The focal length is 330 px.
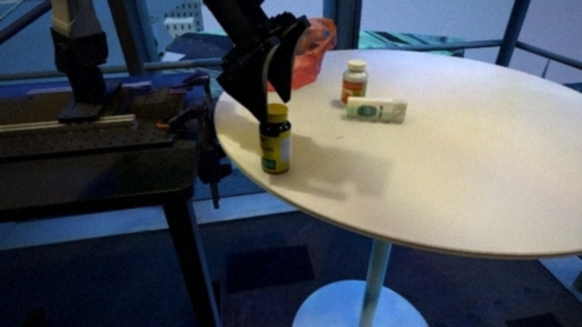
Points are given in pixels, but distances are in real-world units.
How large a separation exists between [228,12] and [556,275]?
6.404ft

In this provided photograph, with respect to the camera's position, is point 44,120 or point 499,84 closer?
point 44,120

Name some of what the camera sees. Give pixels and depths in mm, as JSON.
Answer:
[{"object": "white container", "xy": [384, 108], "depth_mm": 681}]

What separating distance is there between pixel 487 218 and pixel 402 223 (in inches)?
4.78

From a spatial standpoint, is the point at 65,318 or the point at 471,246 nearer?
the point at 471,246

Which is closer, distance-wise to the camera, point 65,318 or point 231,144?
point 231,144

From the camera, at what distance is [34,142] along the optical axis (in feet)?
2.081

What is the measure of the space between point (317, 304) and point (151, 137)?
1.177 meters

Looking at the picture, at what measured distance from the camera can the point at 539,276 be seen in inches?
63.98

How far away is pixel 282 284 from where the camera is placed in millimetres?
1620

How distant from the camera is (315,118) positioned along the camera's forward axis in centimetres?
71.1

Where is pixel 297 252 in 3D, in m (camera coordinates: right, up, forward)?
(0.036, -0.473, 1.786)

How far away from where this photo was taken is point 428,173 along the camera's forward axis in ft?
1.800

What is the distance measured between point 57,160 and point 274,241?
1.369 m

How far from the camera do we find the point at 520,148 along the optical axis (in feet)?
2.019

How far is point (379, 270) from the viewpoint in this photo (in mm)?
1081

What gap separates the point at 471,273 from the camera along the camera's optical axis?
164.7 centimetres

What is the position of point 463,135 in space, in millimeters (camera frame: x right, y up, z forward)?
(337, 54, 654)
